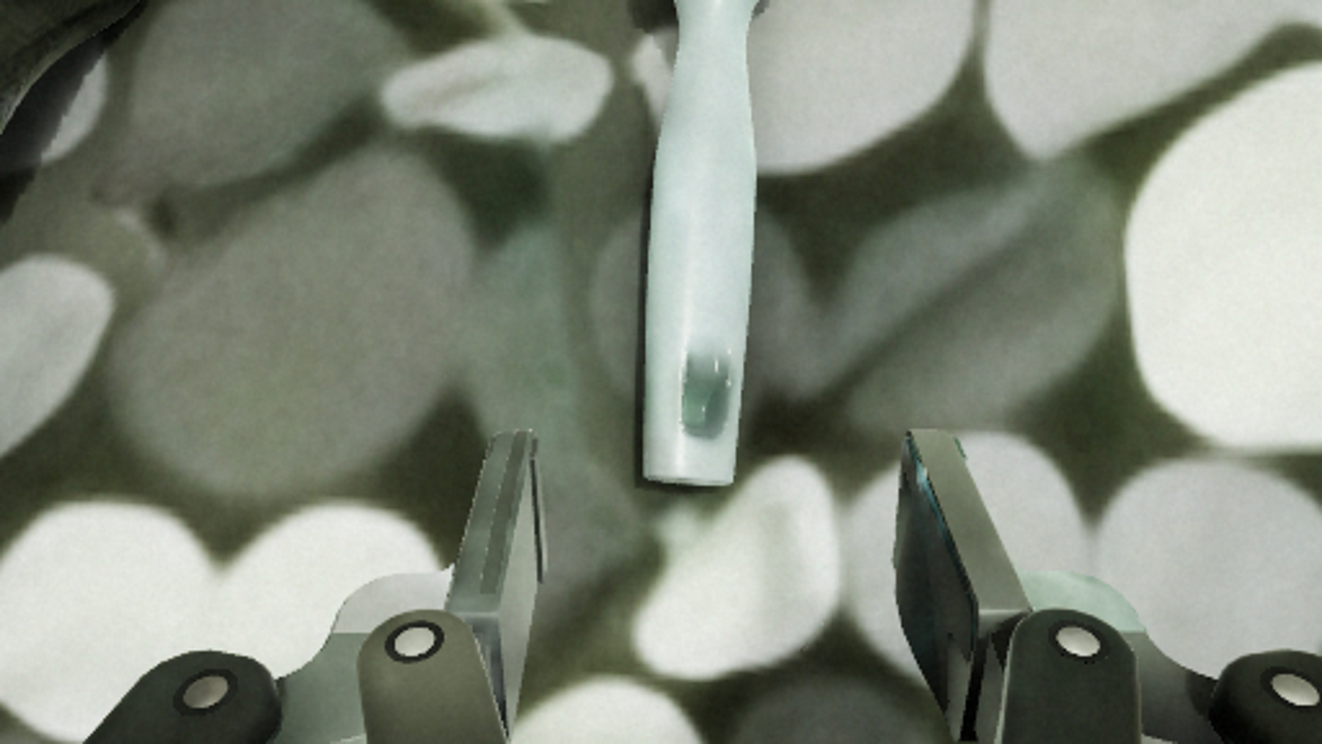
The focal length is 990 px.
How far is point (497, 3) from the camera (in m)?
0.266
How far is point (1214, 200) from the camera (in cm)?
22.9
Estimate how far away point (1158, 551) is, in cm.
21.6
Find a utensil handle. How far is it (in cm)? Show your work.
Pixel: (713, 158)
Edge pixels: (651, 239), (753, 244)
Apparent size = sqrt((753 - 651)**2 + (244 - 239)**2) = 102 px
Physical size ~ 2.3 cm
Depth = focal length * physical size / apparent size = 990 * 2.3 / 102 = 22.3 cm
